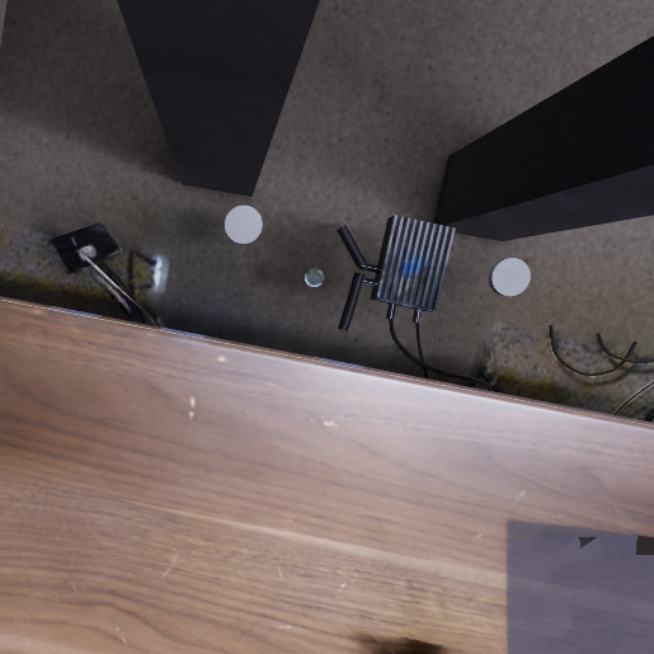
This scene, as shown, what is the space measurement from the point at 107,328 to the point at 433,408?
0.669 ft

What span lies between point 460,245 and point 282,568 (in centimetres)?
100.5

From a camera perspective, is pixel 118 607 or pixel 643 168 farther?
pixel 643 168

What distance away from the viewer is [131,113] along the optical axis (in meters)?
1.159

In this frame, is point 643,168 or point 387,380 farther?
point 643,168

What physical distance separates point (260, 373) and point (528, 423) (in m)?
0.165

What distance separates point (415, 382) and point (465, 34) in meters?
1.075

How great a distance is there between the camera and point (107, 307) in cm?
117.0

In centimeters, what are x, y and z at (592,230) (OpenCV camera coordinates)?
(49.5, -17.9, 133.6)

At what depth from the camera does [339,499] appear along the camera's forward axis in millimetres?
379

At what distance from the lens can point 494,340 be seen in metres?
1.317

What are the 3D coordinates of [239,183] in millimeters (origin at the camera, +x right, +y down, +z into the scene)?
(-164, -251, 1084)

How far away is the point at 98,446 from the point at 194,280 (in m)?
0.876

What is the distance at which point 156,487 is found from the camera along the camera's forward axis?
358 mm

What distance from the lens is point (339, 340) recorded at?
126.0 cm

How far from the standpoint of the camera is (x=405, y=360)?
128.7 cm

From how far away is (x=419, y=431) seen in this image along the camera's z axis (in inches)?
15.15

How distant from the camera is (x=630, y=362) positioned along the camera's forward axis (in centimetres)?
135.7

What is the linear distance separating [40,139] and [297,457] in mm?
1038

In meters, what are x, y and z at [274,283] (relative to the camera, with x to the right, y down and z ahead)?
(-0.115, -0.083, 1.230)
